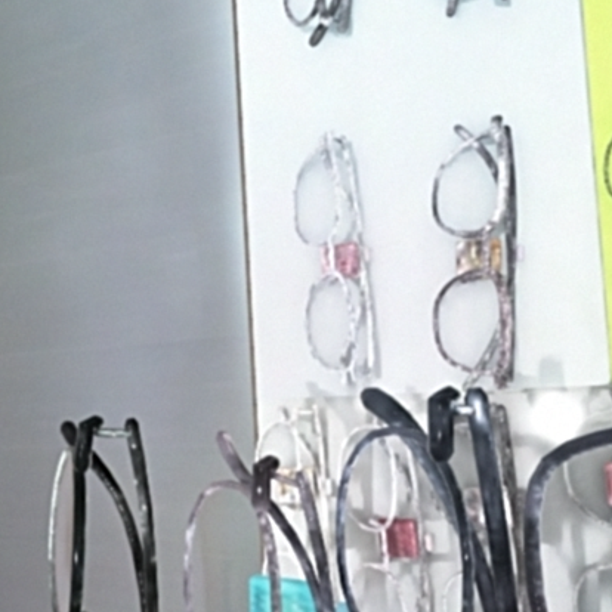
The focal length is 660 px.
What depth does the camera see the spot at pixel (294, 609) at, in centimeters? About 16.8 centimetres.
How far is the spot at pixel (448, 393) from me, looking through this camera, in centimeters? About 14.1 centimetres.
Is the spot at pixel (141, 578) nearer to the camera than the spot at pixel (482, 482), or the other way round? The spot at pixel (482, 482).
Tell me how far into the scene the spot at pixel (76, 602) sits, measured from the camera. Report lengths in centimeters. About 16.0 centimetres.
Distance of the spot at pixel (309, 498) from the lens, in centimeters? About 16.4 centimetres.
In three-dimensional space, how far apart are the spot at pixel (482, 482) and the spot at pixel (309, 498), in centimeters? About 4.3 centimetres.
